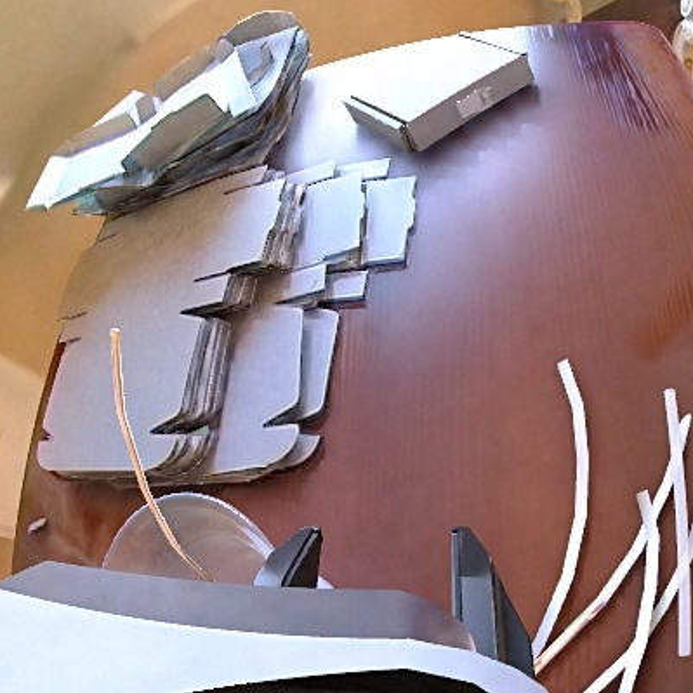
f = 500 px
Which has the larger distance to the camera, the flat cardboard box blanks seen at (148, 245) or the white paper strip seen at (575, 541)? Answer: flat cardboard box blanks
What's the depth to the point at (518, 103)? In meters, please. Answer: 0.344
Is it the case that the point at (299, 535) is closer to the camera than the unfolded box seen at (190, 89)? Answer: Yes
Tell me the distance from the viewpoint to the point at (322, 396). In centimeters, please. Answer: 27.9
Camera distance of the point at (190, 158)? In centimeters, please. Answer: 38.8
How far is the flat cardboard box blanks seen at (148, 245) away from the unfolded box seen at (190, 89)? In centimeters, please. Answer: 20.2
